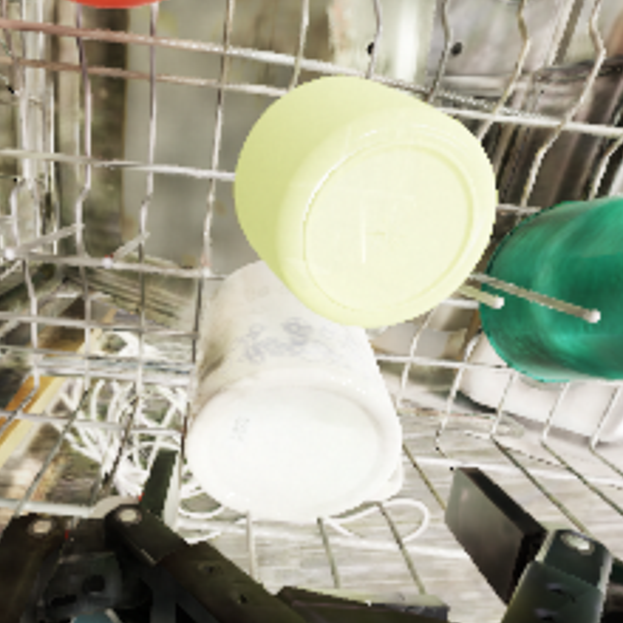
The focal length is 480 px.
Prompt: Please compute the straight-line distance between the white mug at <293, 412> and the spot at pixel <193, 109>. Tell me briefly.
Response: About 41.6 cm apart.

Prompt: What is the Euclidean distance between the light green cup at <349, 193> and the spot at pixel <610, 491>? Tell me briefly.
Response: Somewhere around 123.9 cm.

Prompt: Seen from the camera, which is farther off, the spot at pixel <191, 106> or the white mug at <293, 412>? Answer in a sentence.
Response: It would be the spot at pixel <191, 106>.

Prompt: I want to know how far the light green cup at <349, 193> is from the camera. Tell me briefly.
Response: 13.5 cm.

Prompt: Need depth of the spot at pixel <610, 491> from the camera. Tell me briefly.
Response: Close to 113.8 cm.

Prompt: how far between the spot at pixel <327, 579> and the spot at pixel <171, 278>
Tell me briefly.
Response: Looks like 89.3 cm.

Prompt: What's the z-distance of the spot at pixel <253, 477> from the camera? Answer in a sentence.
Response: That's 18.4 cm.

